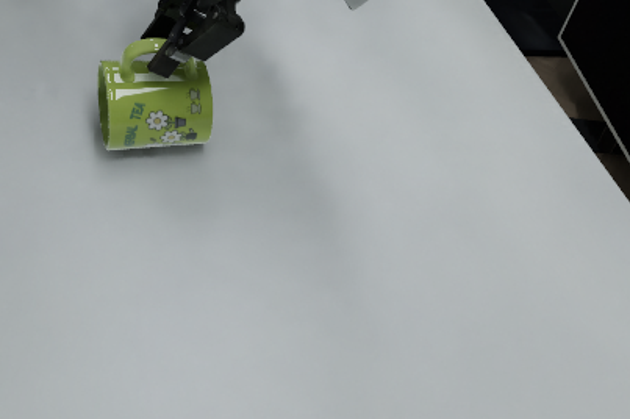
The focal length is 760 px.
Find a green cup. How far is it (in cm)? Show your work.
Position in the image: (133, 118)
Opposite edges: (150, 37), (158, 146)
Size in the image = sqrt((158 - 150)**2 + (146 - 37)**2) = 109 px
True size ~ 10.7 cm
Distance = focal length * true size / size in the image = 760 * 10.7 / 109 = 74.6 cm
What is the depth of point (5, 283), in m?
0.611
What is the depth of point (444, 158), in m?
0.854
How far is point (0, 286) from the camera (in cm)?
60.8
